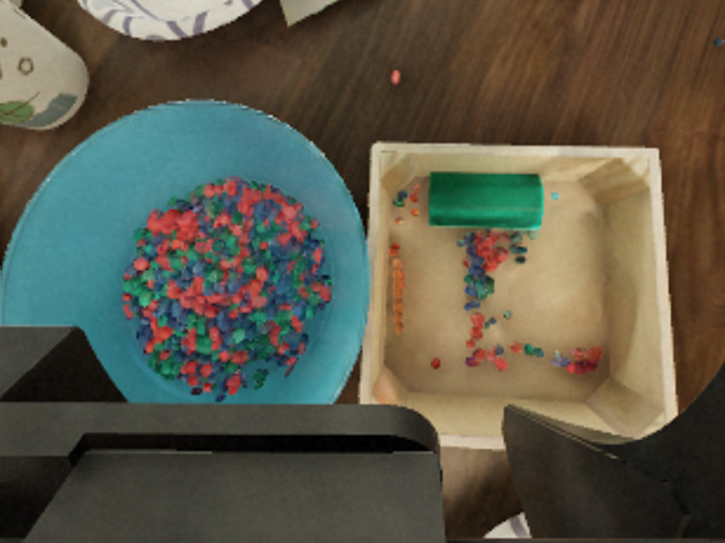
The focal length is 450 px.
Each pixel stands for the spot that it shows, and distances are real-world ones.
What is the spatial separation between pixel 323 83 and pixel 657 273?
21.2 cm

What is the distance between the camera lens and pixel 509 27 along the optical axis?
25.1 cm

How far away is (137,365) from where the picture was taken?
0.891 feet

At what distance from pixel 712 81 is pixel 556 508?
264 mm

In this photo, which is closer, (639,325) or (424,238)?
(639,325)

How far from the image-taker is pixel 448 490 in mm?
268

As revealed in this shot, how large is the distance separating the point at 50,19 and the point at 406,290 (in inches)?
12.08

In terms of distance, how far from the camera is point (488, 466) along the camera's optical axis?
26.4 centimetres

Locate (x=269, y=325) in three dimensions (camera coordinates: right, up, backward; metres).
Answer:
(-0.050, -0.023, -0.271)

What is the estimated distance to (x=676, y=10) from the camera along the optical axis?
0.23 meters

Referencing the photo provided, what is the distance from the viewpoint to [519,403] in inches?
9.78

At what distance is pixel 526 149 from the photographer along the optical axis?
0.638 feet

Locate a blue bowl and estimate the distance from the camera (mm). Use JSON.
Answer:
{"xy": [67, 283], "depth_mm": 253}

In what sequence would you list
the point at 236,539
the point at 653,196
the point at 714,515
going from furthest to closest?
the point at 653,196 → the point at 714,515 → the point at 236,539

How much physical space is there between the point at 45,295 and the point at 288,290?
0.386 ft

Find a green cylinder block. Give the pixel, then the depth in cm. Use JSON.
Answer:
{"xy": [502, 198], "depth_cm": 22.6}

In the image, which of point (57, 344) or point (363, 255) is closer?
point (57, 344)

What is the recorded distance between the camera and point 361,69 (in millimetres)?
267

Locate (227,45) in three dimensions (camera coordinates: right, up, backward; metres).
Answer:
(-0.088, 0.154, -0.280)

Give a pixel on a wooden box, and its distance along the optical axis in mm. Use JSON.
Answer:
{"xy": [573, 259], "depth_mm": 247}
